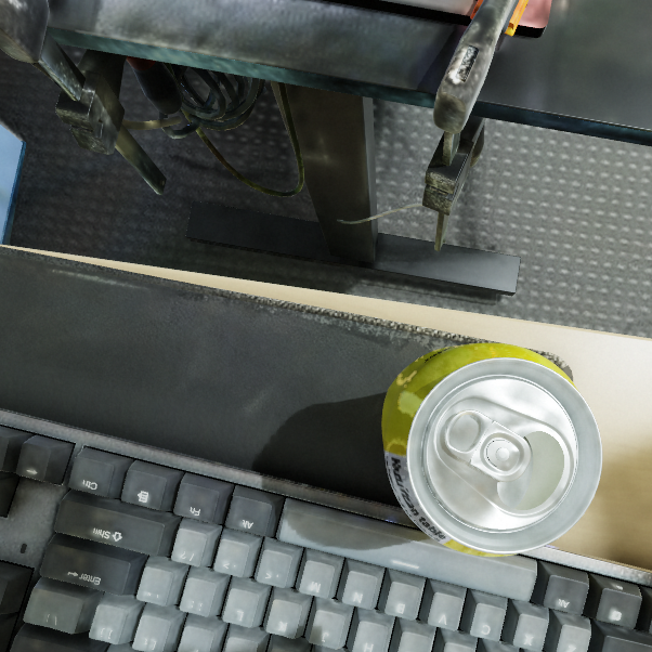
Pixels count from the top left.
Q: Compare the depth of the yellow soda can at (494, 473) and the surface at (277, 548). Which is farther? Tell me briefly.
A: The surface at (277, 548) is the farther one.
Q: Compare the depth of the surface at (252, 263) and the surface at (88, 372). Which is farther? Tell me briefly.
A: The surface at (252, 263) is the farther one.
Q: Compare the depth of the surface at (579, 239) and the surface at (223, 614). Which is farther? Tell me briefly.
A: The surface at (579, 239) is the farther one.
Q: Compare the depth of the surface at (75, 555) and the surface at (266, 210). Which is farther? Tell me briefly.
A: The surface at (266, 210) is the farther one.
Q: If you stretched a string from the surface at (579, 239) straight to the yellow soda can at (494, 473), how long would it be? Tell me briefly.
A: About 102.5 centimeters, straight-line.
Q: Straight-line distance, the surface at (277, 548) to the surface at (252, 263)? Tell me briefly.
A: Somewhere around 90.5 centimeters.
